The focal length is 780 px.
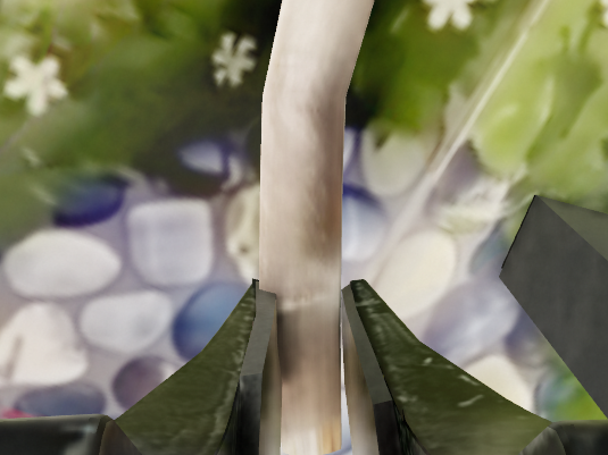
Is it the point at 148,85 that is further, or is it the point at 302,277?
the point at 148,85

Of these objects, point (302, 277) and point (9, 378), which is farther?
point (9, 378)

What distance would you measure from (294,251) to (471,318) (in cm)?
25.6

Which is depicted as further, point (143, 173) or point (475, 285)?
point (475, 285)

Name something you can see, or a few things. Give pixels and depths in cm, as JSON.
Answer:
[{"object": "split firewood strip", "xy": [314, 125], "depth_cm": 12.3}]

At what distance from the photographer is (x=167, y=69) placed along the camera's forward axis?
30.6cm

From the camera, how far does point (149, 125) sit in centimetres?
31.4

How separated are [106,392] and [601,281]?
0.223 metres

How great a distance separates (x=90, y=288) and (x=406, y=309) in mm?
144

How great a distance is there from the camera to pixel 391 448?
8.5 centimetres

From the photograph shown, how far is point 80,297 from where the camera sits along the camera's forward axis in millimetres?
341

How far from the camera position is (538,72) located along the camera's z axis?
0.325 metres

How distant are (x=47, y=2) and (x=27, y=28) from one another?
0.013 m

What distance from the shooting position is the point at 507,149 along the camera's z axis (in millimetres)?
338

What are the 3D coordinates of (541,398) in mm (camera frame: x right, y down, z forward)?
(120, 87, 398)

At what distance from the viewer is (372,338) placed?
10.8 centimetres

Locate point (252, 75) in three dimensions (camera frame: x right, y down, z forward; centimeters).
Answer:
(-2.1, -6.1, 31.1)

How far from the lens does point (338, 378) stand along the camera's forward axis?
5.78 inches
